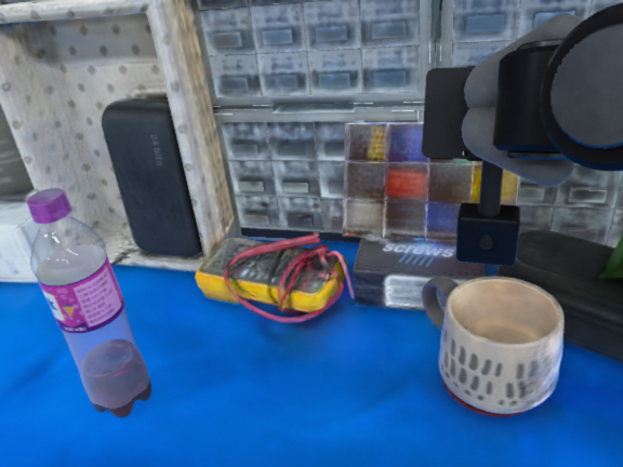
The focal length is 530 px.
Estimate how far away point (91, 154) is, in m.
0.77
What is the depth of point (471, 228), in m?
0.38
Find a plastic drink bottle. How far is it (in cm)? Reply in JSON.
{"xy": [91, 338], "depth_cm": 46.5}
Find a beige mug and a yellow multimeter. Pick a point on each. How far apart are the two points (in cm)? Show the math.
Beige mug: at (499, 351), depth ≈ 42.4 cm
Yellow multimeter: at (234, 269), depth ≈ 64.0 cm
Gap across the image ≈ 23.6 cm
Depth gap = 64.0 - 42.4 = 21.6 cm
Distance = √(gap across the image² + depth gap²) = √(23.6² + 21.6²) = 32.0 cm
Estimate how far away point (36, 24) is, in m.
0.68
